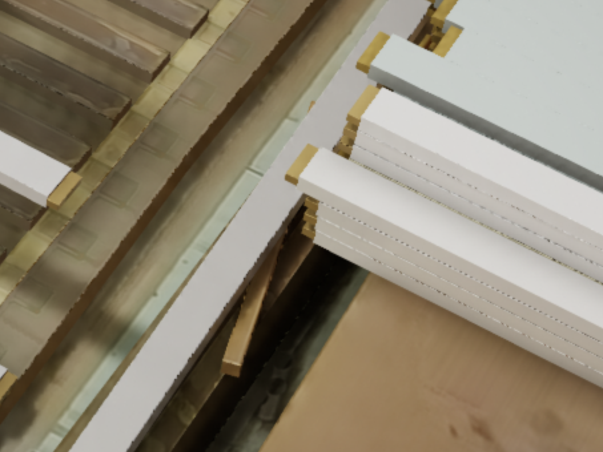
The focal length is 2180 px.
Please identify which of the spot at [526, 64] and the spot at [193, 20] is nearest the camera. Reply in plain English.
Pretty sure it's the spot at [526, 64].

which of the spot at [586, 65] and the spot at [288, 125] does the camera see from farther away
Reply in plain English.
The spot at [288, 125], it's more distant.

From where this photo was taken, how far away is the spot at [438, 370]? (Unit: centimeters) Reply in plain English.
Approximately 98.2 centimeters.

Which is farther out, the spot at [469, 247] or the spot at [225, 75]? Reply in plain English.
The more distant is the spot at [225, 75].

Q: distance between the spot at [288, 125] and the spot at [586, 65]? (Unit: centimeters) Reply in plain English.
33.5 centimeters

